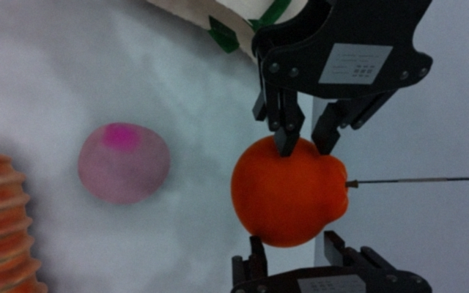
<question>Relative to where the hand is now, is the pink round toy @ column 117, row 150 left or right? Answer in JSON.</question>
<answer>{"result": "left"}</answer>
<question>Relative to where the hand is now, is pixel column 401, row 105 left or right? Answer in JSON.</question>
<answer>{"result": "right"}</answer>
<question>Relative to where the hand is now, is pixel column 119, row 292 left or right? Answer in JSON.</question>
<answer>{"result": "left"}</answer>
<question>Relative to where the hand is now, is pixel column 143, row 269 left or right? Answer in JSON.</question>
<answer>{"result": "left"}</answer>
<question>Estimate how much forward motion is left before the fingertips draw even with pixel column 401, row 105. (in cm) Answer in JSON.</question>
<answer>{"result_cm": 16.6}</answer>
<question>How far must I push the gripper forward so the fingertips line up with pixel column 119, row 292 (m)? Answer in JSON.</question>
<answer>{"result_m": 0.040}</answer>
